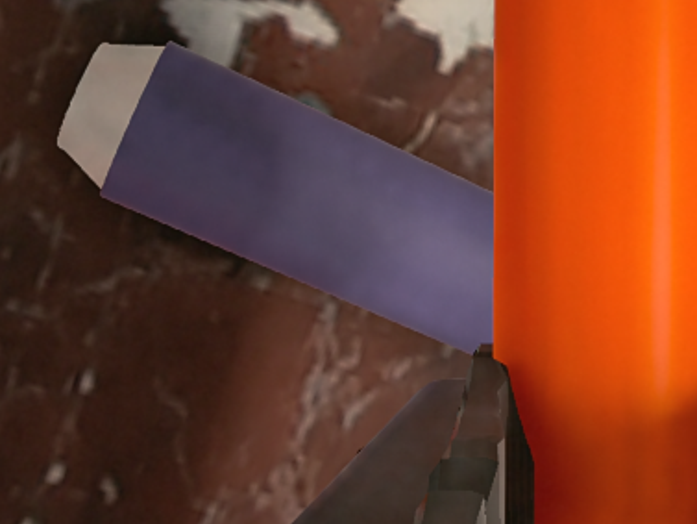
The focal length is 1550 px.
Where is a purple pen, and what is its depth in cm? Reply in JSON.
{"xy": [335, 178], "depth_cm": 13.8}
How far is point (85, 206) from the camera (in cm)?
14.7
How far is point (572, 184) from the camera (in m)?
0.090
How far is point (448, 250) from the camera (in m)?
0.140
